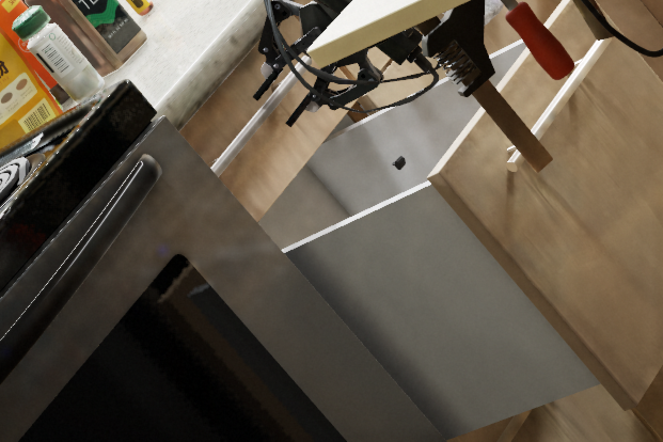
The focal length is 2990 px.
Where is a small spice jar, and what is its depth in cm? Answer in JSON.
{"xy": [50, 35], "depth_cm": 322.7}
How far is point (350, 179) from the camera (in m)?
3.205
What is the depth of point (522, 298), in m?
2.790
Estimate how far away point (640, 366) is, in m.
2.788
